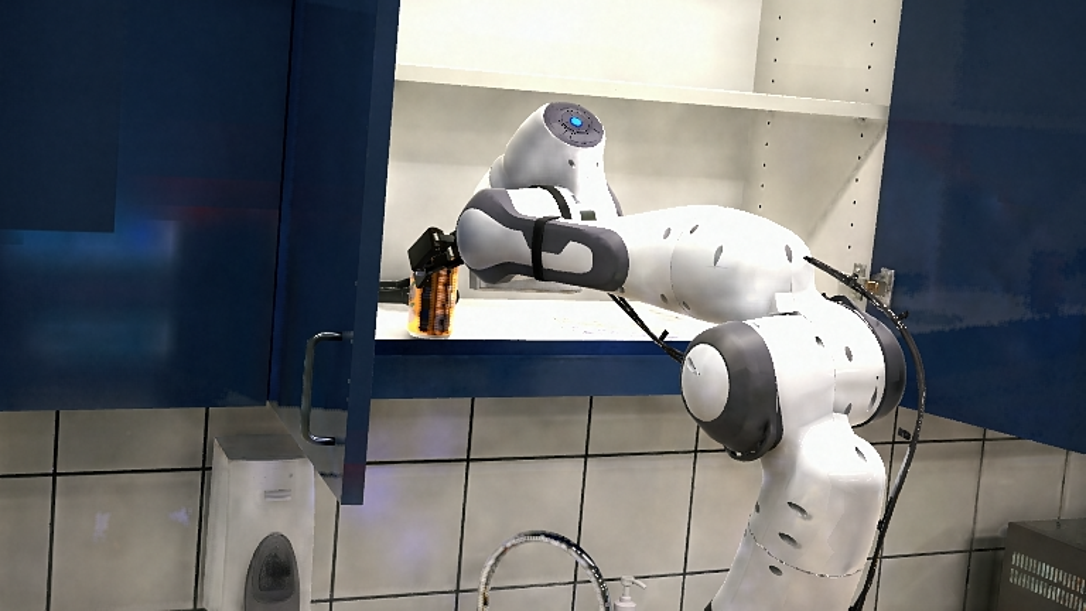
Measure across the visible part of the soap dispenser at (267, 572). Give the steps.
Physical size ≈ 7.0 cm
Edge pixels: (247, 572), (298, 572)
Size in the image = 298 - 247 = 51 px
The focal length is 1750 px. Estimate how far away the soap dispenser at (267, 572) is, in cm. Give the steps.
Depth = focal length × physical size / size in the image = 1750 × 7.0 / 51 = 240.2 cm
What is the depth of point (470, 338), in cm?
218.2
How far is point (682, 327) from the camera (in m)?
2.447
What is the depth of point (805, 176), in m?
2.603
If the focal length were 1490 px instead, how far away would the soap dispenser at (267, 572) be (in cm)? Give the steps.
Depth = focal length × physical size / size in the image = 1490 × 7.0 / 51 = 204.5 cm
